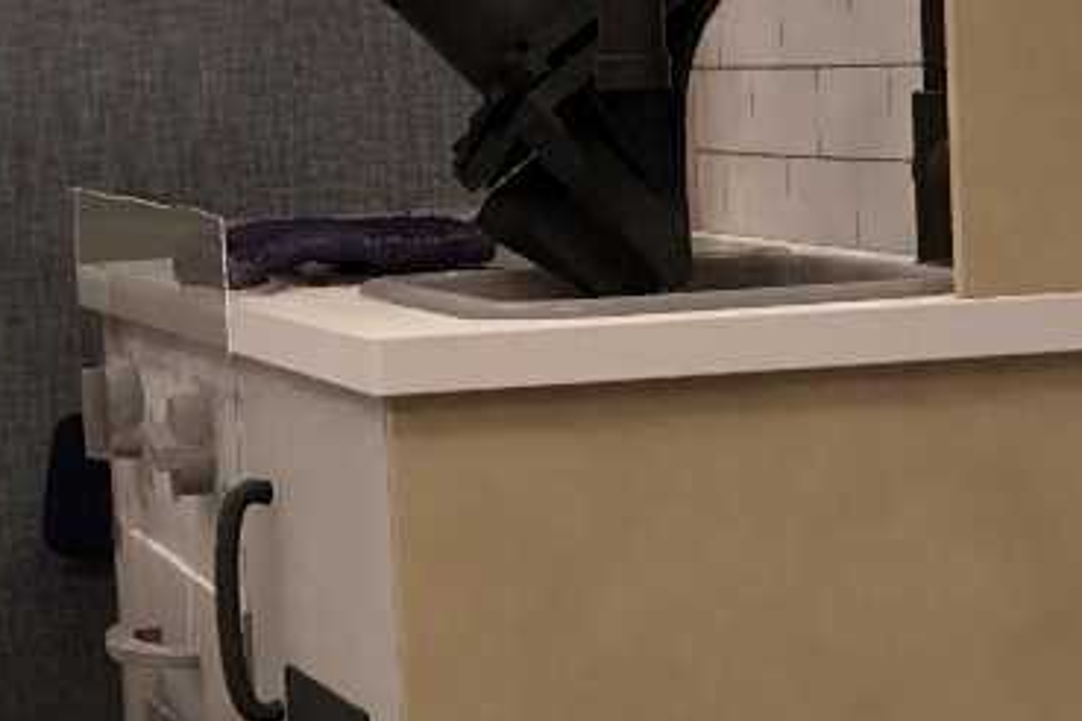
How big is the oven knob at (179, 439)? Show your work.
Actual size ≈ 3.9 cm
Opposite edges: (173, 395), (187, 494)
Apparent size = √((187 − 173)² + (494 − 395)²) = 100 px
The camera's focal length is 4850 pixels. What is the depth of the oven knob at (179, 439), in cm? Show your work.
Distance = focal length × actual size / apparent size = 4850 × 3.9 / 100 = 189.2 cm
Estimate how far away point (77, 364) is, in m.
2.266
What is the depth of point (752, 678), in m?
1.594
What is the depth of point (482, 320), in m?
1.607
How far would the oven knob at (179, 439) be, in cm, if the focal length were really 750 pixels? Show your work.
Distance = focal length × actual size / apparent size = 750 × 3.9 / 100 = 29.2 cm
